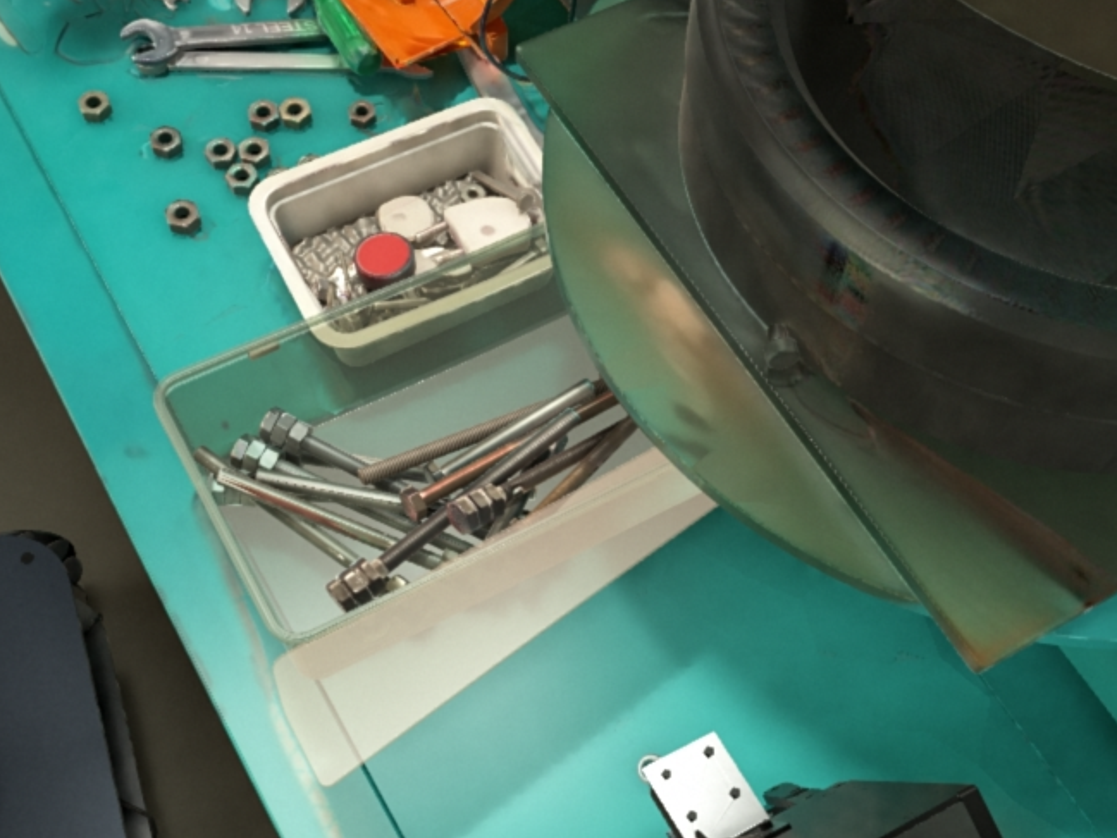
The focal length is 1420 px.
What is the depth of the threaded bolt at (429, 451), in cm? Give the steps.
Actual size: about 8.9 cm
Opposite edges: (359, 478), (519, 417)
Size in the image = sqrt((519 - 359)^2 + (478 - 417)^2) = 171 px
Distance = focal length * actual size / size in the image = 1420 * 8.9 / 171 = 73.9 cm
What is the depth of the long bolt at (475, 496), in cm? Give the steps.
Actual size: about 15.2 cm
Opposite edges: (335, 602), (579, 418)
Size in the image = sqrt((579 - 335)^2 + (602 - 418)^2) = 306 px
Distance = focal length * actual size / size in the image = 1420 * 15.2 / 306 = 70.5 cm
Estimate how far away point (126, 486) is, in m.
0.729
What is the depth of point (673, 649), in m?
0.701
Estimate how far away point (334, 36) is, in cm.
83.6
